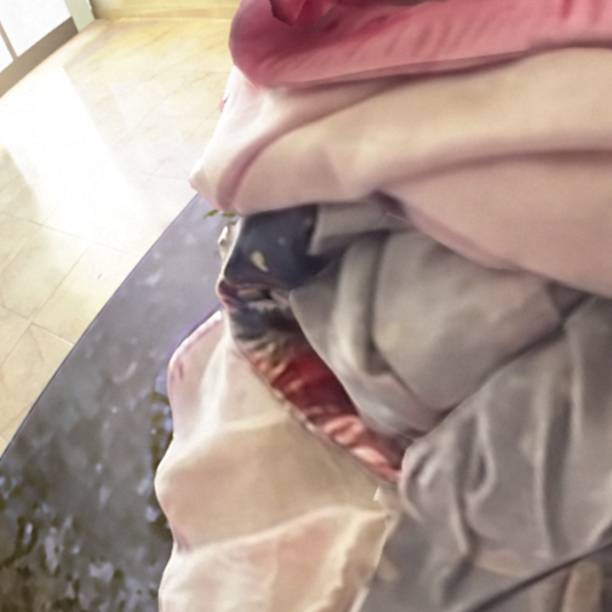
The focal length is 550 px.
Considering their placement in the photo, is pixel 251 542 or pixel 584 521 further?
pixel 251 542

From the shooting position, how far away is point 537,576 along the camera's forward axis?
13.2 cm

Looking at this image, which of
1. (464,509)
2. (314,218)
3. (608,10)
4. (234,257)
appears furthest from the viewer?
(234,257)

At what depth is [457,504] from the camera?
0.132m

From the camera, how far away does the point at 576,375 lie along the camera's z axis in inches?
4.38

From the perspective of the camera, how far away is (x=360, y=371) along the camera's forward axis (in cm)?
14.8

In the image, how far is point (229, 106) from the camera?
0.731 feet

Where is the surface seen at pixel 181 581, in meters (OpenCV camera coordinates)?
(-0.047, 0.094, 0.174)

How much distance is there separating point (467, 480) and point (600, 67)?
10.3cm

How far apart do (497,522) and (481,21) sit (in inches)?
5.21

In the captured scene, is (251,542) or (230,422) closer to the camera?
(251,542)

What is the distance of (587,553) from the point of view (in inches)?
4.52

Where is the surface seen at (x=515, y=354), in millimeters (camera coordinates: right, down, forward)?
(49, 11, 121)

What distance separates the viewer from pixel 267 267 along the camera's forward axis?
188mm

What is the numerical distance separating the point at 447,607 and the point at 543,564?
36 millimetres

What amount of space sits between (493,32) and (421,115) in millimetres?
30

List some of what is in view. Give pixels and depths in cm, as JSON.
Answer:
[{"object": "grey garment", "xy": [413, 320], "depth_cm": 13.7}]

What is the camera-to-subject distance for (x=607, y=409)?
0.106 m
